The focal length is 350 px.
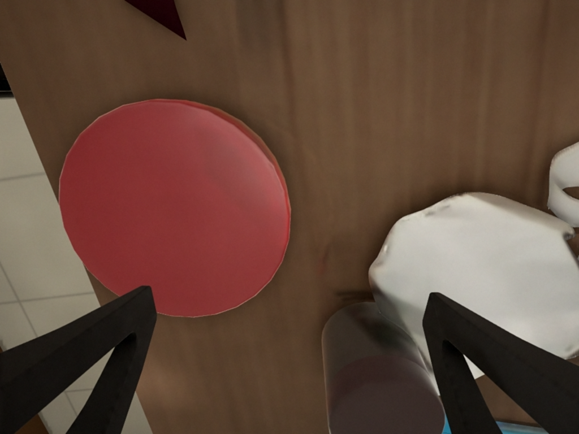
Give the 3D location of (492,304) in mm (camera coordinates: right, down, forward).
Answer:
(108, 47, 184)

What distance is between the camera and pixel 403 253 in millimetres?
173

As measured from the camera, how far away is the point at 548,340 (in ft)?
0.655

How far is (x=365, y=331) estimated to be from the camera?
0.594 ft

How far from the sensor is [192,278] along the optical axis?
17.4 cm

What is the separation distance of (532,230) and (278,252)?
0.123 metres

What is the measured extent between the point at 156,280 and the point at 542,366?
0.520ft

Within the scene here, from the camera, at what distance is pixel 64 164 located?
0.155 metres

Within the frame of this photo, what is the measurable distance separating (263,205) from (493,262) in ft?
0.388

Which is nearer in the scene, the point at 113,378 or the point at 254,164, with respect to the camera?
the point at 113,378

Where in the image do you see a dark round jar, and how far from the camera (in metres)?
(366, 331), 0.181 metres

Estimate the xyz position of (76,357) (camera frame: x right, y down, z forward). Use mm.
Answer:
(-46, 30, 74)

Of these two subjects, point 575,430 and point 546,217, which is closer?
point 575,430

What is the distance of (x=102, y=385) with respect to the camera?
3.69 inches

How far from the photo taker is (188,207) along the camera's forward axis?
160mm

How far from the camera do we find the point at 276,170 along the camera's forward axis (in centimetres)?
15.4

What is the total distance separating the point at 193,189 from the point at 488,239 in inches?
5.60

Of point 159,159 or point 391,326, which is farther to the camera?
point 391,326
